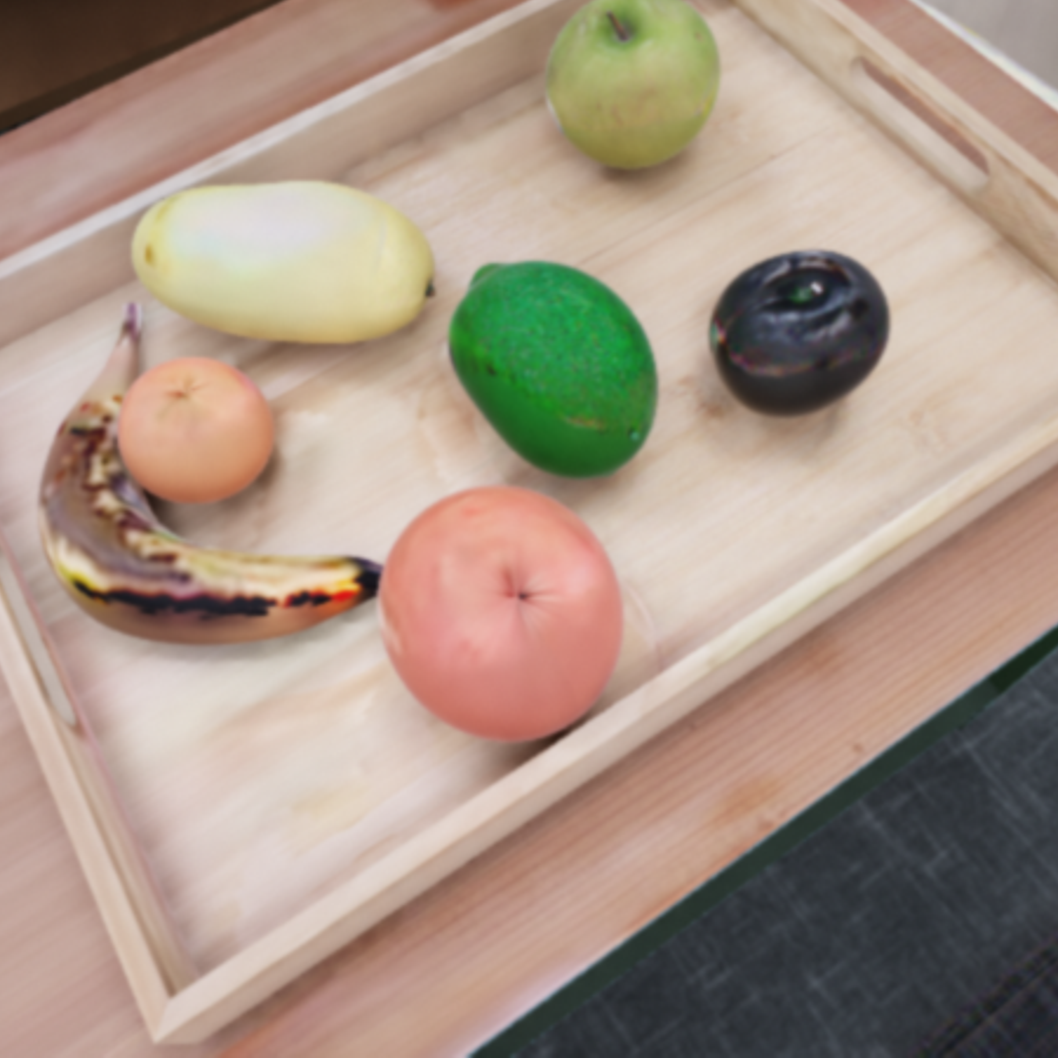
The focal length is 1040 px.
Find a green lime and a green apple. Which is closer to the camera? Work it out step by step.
Green lime: pixel (539, 353), depth ≈ 33.9 cm
Green apple: pixel (643, 104), depth ≈ 40.2 cm
Compare the depths: 33.9 < 40.2
Closer to the camera: green lime
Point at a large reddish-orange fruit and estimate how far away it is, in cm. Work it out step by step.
Pixel: (534, 605)
Opposite edges: (444, 498), (559, 728)
Size in pixels = √((559 - 444)² + (728 - 498)²) = 257 px
Physical size ≈ 7.7 cm
Depth = focal length × physical size / size in pixels = 1040 × 7.7 / 257 = 31.2 cm
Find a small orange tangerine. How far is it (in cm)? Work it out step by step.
Pixel: (217, 417)
Opposite edges: (117, 430), (275, 430)
Size in pixels = 275 - 117 = 158 px
Physical size ≈ 5.4 cm
Depth = focal length × physical size / size in pixels = 1040 × 5.4 / 158 = 35.5 cm
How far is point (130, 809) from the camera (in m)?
0.341
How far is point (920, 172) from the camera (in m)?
0.440
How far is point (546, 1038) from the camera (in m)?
0.734
